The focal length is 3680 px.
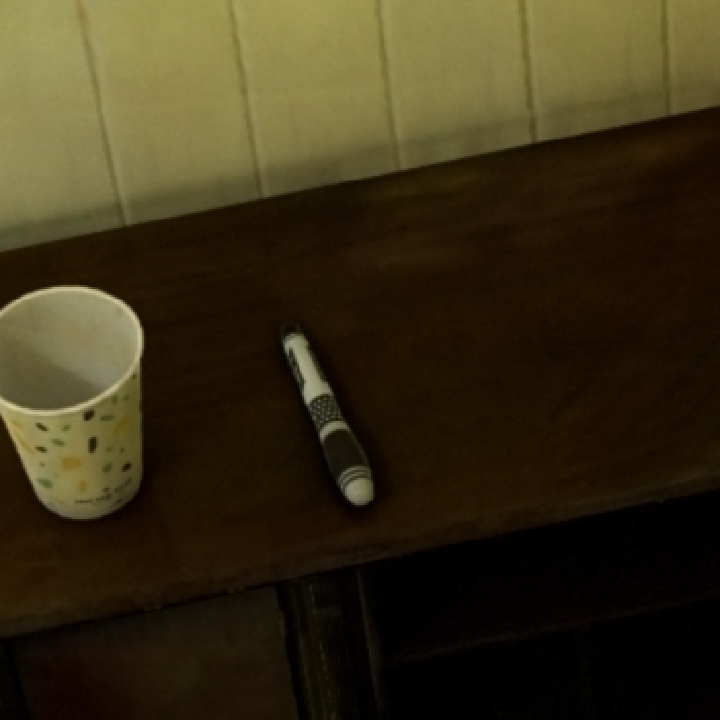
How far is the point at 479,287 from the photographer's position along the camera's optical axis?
6.907ft

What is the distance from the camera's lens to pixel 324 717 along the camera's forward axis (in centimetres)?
211.9

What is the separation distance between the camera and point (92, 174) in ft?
7.09

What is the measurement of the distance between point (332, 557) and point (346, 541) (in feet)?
0.04

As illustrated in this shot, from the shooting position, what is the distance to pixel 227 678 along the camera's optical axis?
2.07m

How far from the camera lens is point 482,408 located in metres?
2.05

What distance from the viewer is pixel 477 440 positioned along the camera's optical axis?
6.674 feet

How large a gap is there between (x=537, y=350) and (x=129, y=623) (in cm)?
27.6

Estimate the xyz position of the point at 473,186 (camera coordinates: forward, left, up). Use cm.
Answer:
(215.6, -6.6, 10.2)

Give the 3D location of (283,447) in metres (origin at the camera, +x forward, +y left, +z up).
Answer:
(2.043, 0.042, -0.049)

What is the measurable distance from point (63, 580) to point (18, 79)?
0.30m

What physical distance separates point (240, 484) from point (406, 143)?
0.27m

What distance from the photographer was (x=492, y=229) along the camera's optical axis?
2.13m

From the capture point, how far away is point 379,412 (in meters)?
2.05
